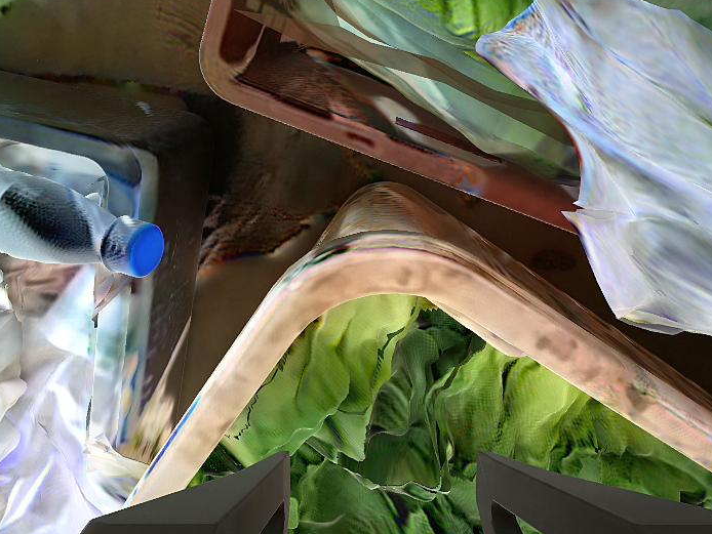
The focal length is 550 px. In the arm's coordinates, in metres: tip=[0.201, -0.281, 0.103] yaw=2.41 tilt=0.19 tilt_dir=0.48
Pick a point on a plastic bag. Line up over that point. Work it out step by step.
Plastic bag: pixel (679, 198)
Going straight down, the gripper lands at: (380, 273)
Error right in the picture ≈ 0.082 m
Error up in the picture ≈ 0.069 m
Picture right, in the arm's axes = (cos(yaw), sin(yaw)) = (cos(2.41), sin(2.41)) = (-0.744, 0.668)
Picture up, in the arm's axes = (-sin(yaw), cos(yaw)) = (-0.668, -0.744)
Move = error right × picture right + error up × picture up = 0.082 × (-0.744, 0.668) + 0.069 × (-0.668, -0.744) = (-0.107, 0.003) m
Target = tip + move = (0.201, -0.281) + (-0.107, 0.003) = (0.094, -0.278) m
Length of the move = √((-0.107)² + 0.003²) = 0.107 m
Lined up before the move (within 0.02 m)? 0.107 ≥ 0.02, so no
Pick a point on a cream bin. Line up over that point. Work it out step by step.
Cream bin: pixel (537, 318)
Going straight down, the gripper lands at: (380, 273)
Error right in the picture ≈ 0.073 m
Error up in the picture ≈ -0.006 m
Picture right, in the arm's axes = (cos(yaw), sin(yaw)) = (cos(2.41), sin(2.41)) = (-0.744, 0.668)
Picture up, in the arm's axes = (-sin(yaw), cos(yaw)) = (-0.668, -0.744)
Move = error right × picture right + error up × picture up = 0.073 × (-0.744, 0.668) + (-0.006) × (-0.668, -0.744) = (-0.050, 0.053) m
Target = tip + move = (0.201, -0.281) + (-0.050, 0.053) = (0.151, -0.228) m
Length of the move = √((-0.050)² + 0.053²) = 0.073 m
Lined up before the move (within 0.02 m)? 0.073 ≥ 0.02, so no
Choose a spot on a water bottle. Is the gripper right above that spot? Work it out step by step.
Water bottle: pixel (34, 205)
Going straight down, the gripper lands at: (380, 273)
Error right in the picture ≈ -0.222 m
Error up in the picture ≈ 0.020 m
Picture right, in the arm's axes = (cos(yaw), sin(yaw)) = (cos(2.41), sin(2.41)) = (-0.744, 0.668)
Picture up, in the arm's axes = (-sin(yaw), cos(yaw)) = (-0.668, -0.744)
Move = error right × picture right + error up × picture up = -0.222 × (-0.744, 0.668) + 0.020 × (-0.668, -0.744) = (0.152, -0.163) m
Target = tip + move = (0.201, -0.281) + (0.152, -0.163) = (0.353, -0.444) m
Length of the move = √(0.152² + (-0.163)²) = 0.223 m
Lined up (within 0.02 m)? 0.223 ≥ 0.02, so no
